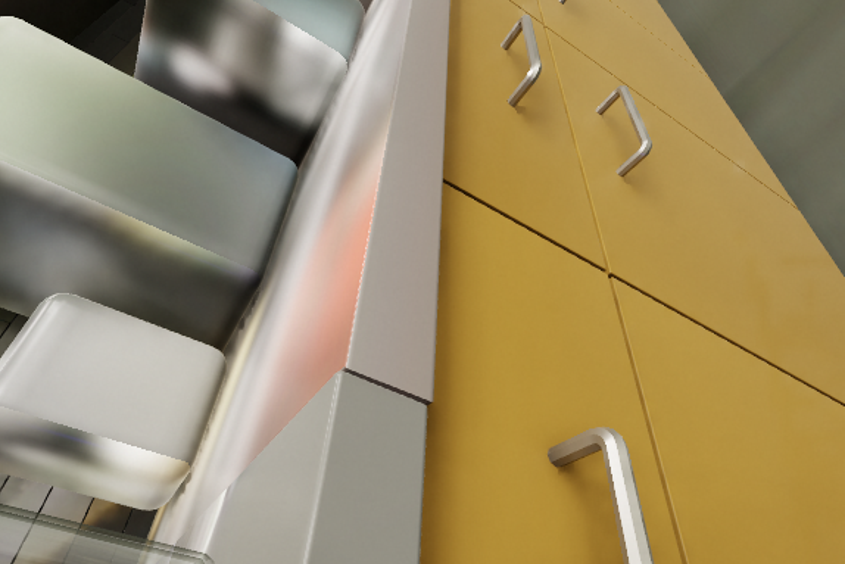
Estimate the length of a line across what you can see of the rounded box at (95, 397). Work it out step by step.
Actual span ≈ 18.1 cm
Opposite edges: (63, 488), (125, 313)
Span in the image = √((125 − 63)² + (488 − 313)²) = 186 px
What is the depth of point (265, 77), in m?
0.67
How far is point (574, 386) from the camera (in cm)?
27.6
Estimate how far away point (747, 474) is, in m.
0.31
